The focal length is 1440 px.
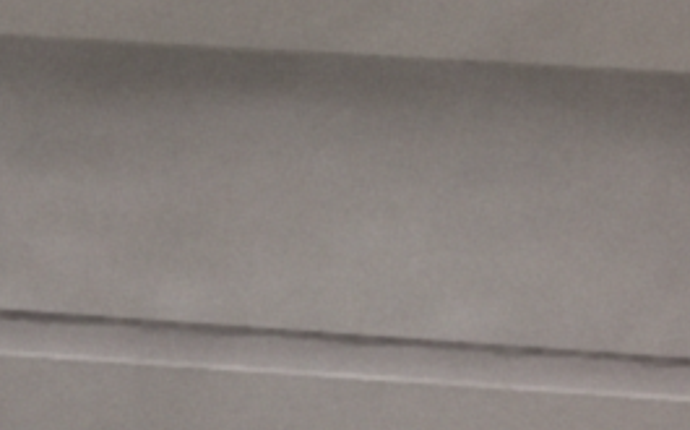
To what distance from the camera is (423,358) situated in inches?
16.61

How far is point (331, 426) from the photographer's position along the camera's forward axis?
0.43 meters

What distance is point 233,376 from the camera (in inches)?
16.17

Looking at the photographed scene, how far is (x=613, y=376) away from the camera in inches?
16.85

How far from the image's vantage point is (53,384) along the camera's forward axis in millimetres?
410

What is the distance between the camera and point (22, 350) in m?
0.40

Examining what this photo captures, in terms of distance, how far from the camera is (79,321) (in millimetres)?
412
